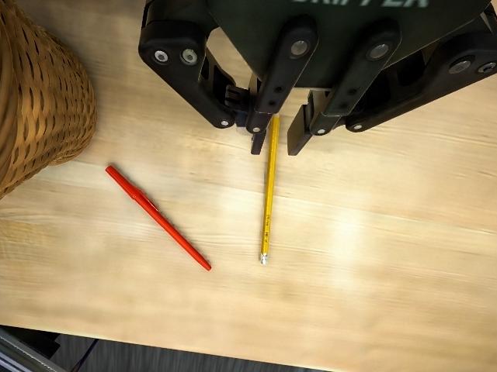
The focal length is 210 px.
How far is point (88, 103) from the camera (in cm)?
18.5
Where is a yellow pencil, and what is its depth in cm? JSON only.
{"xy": [275, 118], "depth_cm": 19.1}
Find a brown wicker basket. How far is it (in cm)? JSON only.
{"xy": [23, 88], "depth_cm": 10.0}
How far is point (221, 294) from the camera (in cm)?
25.3
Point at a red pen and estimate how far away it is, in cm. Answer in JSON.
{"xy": [183, 242], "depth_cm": 22.6}
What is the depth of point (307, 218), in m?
0.226
